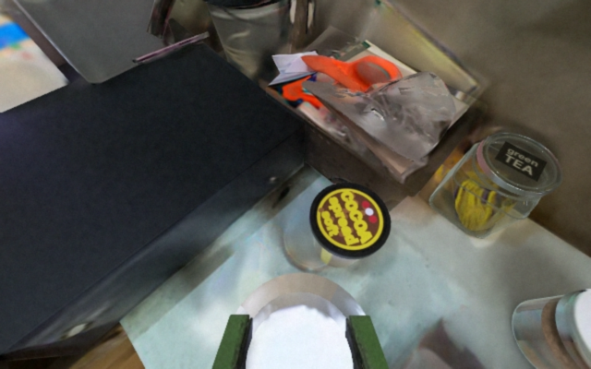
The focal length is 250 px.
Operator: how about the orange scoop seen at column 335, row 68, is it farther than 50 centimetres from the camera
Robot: No.
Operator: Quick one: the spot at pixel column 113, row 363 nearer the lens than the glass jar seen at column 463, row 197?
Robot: No.
